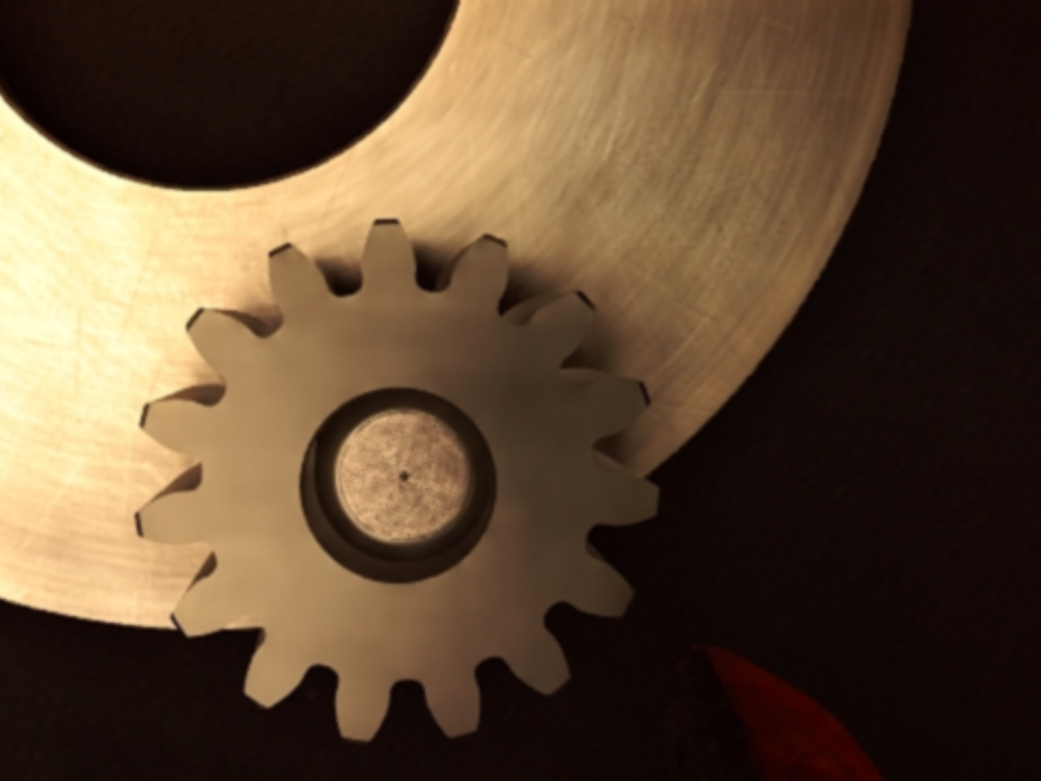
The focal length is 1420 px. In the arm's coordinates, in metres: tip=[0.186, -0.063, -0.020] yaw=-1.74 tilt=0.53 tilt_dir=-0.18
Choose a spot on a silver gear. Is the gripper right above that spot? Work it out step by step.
Silver gear: at (445, 337)
Going straight down, the gripper lands at: (252, 580)
Error right in the image ≈ 0.017 m
Error up in the image ≈ 0.024 m
Image right, in the arm's axes = (cos(yaw), sin(yaw)) = (cos(-1.74), sin(-1.74)) = (-0.168, -0.986)
Image up, in the arm's axes = (-sin(yaw), cos(yaw)) = (0.986, -0.168)
Move = error right × image right + error up × image up = 0.017 × (-0.168, -0.986) + 0.024 × (0.986, -0.168) = (0.021, -0.021) m
Goal = tip + move = (0.186, -0.063) + (0.021, -0.021) = (0.207, -0.084) m
Length of the move = √(0.021² + (-0.021)²) = 0.030 m
Lined up (within 0.02 m)? 0.030 ≥ 0.02, so no
